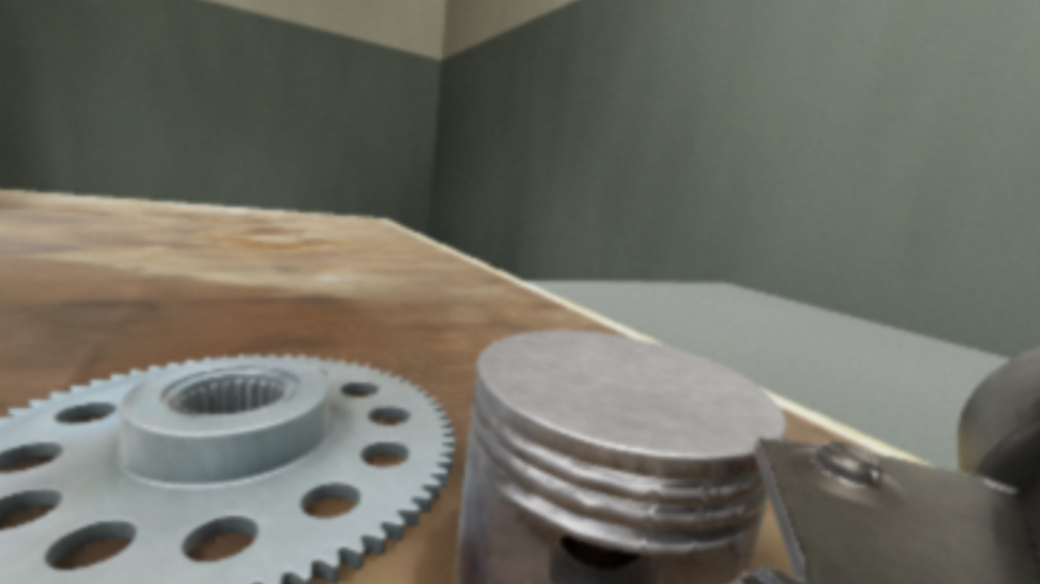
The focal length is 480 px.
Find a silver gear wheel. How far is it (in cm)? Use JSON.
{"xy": [205, 449], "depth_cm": 9.6}
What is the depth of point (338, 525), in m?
0.091
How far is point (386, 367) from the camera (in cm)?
17.8
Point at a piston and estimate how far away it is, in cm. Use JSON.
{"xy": [573, 401], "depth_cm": 7.2}
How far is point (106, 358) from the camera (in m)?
0.157
